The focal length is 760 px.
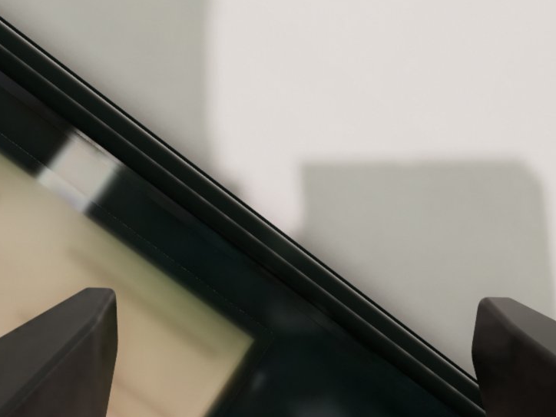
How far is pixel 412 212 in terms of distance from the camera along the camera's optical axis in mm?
169

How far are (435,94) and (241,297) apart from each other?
69 mm

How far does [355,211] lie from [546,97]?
2.23 inches

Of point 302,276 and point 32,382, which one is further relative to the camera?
point 302,276

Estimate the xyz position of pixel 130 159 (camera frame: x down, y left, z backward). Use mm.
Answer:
(-9, 26, -135)

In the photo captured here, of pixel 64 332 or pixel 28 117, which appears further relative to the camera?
pixel 28 117

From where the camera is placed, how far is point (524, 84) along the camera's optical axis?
7.12 inches

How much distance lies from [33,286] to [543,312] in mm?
113

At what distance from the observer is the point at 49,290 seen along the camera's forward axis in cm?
12.8

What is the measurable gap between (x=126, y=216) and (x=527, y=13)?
0.361 ft

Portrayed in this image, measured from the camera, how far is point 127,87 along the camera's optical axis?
154 millimetres

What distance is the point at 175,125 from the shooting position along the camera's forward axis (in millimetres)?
156

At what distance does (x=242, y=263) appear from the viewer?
138mm

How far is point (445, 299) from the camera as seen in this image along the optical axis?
0.169 meters

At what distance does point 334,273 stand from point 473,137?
49mm

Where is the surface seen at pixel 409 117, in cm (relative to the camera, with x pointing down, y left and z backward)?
(-2.0, -2.9, -17.1)

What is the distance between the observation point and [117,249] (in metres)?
0.132

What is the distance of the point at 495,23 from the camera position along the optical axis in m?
0.180

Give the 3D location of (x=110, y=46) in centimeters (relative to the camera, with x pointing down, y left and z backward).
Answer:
(-3.3, 3.4, -15.4)

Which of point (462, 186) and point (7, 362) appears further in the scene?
point (462, 186)

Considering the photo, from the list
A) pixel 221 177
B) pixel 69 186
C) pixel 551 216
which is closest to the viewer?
pixel 69 186

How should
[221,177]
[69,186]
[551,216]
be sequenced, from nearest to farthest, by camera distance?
[69,186] → [221,177] → [551,216]
